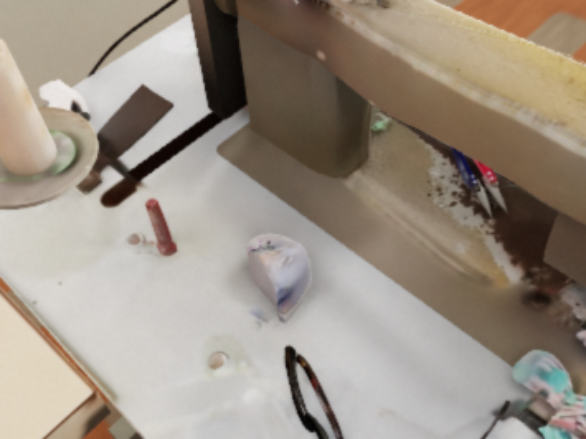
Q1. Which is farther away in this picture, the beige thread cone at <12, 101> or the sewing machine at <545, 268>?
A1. The sewing machine.

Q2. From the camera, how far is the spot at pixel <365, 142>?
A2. It's about 723 millimeters away.

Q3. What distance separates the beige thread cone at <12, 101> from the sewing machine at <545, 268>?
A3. Close to 484 millimeters.

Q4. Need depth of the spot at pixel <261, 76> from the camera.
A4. About 699 millimeters.

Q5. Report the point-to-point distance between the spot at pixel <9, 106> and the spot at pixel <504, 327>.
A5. That's roughly 445 millimeters.

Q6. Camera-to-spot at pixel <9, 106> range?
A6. I'd estimate 463 millimeters.

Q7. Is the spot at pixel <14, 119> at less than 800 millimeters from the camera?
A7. Yes

